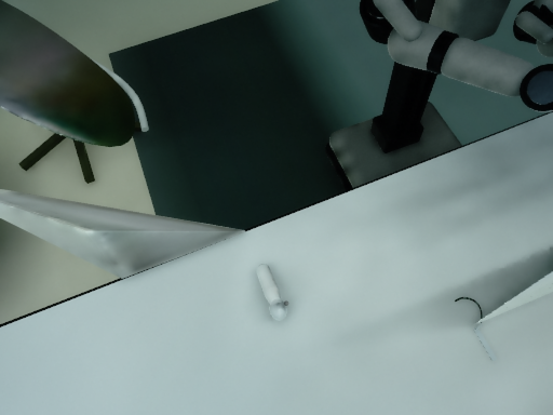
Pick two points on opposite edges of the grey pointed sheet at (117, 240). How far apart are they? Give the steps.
Real size ≈ 14.1 cm
Opposite edges: (112, 273), (122, 209)
Size in pixels = √((122 − 112)² + (273 − 209)²) = 65 px
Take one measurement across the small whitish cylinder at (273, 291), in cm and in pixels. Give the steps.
Real size ≈ 12.4 cm
Opposite edges: (264, 263), (283, 318)
Size in pixels = √((283 − 264)² + (318 − 263)²) = 58 px
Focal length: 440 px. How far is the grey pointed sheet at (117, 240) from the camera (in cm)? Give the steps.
Depth = focal length × real size / size in pixels = 440 × 14.1 / 65 = 95.4 cm
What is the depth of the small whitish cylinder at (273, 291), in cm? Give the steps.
Depth = focal length × real size / size in pixels = 440 × 12.4 / 58 = 94.1 cm
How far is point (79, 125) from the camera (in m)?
1.610
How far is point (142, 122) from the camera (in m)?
1.595
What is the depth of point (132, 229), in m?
0.902
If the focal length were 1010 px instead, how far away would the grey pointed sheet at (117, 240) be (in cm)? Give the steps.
Depth = focal length × real size / size in pixels = 1010 × 14.1 / 65 = 219.1 cm
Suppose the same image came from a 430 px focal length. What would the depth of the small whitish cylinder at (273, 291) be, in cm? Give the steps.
Depth = focal length × real size / size in pixels = 430 × 12.4 / 58 = 91.9 cm
